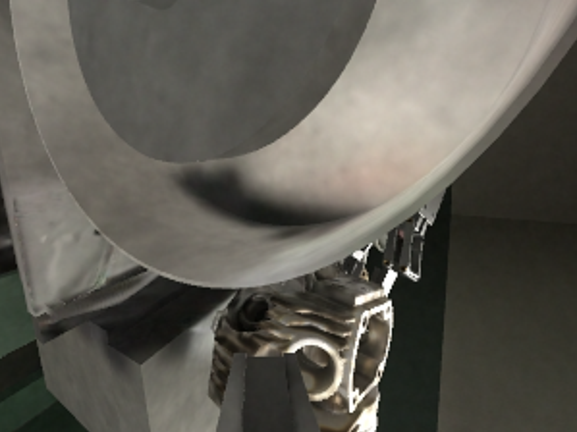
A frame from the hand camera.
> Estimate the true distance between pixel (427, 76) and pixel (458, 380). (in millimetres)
About 1494 millimetres apart.
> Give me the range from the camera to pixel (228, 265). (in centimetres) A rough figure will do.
The depth is 10 centimetres.
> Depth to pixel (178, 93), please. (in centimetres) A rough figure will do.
9 centimetres or so.
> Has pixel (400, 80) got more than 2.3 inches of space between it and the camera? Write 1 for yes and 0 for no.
1
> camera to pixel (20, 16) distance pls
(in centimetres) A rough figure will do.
Depth: 12 centimetres.
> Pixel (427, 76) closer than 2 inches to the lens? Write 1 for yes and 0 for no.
0
